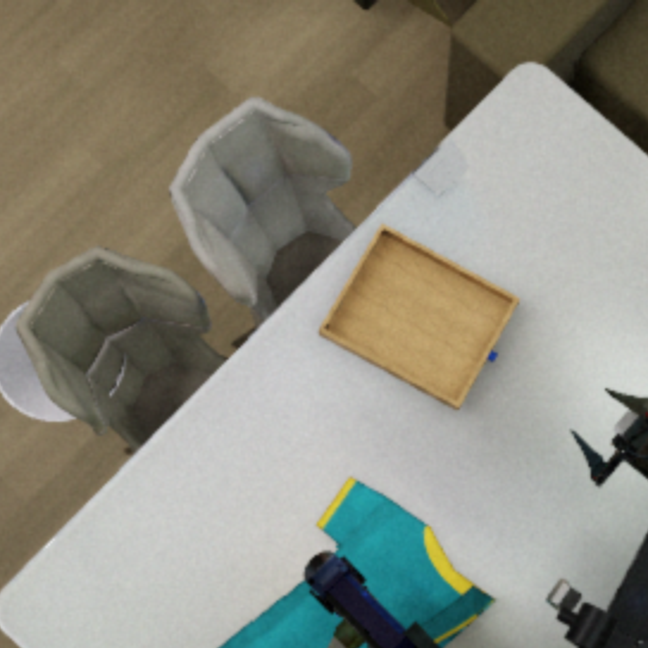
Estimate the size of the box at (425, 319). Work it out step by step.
Actual span ≈ 29.8 cm
Edge pixels: (350, 278), (495, 358)
Span in the image = √((495 − 350)² + (358 − 278)²) = 166 px
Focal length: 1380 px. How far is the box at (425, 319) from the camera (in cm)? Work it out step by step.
Distance = focal length × actual span / span in the image = 1380 × 29.8 / 166 = 247.7 cm
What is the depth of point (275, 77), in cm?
334.3
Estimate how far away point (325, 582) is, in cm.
205.8
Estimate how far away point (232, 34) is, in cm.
335.5
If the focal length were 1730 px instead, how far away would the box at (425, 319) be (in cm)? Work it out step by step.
Distance = focal length × actual span / span in the image = 1730 × 29.8 / 166 = 310.6 cm
